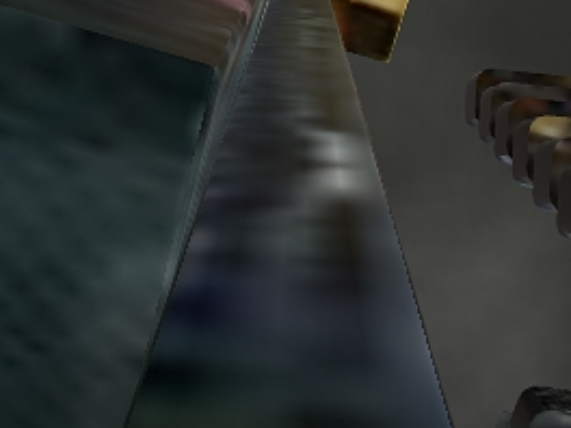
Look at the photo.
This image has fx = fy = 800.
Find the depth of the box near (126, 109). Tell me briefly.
About 5.9 cm from the camera.
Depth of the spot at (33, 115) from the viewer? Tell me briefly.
The depth is 5.9 cm.
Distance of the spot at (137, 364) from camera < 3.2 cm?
No.
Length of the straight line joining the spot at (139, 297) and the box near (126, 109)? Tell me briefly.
Around 1.6 cm.
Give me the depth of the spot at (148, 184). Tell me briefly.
Approximately 6.1 cm.
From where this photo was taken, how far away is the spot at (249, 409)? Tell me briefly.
That's 5.1 cm.
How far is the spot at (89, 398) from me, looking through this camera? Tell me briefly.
Estimated at 7.0 cm.
